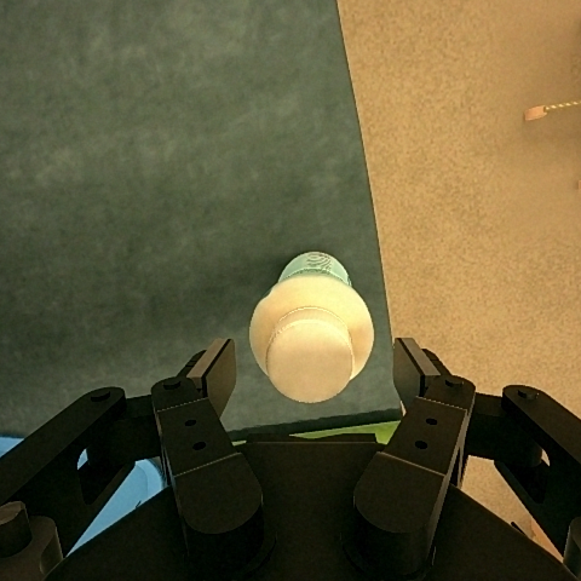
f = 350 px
[INFO] alignment offset from the gripper's centerline to the yogurt bottle at (311, 274): 0.2 centimeters to the left and 3.0 centimeters up.
[INFO] pixel (122, 242) in-plane TCP correction: 17.3 centimeters to the left and 3.3 centimeters up.
[INFO] distance from fingertips to pixel (241, 346): 19.4 centimeters.
[INFO] the yogurt bottle at (311, 274) axial distance ahead of gripper: 3.6 centimeters.
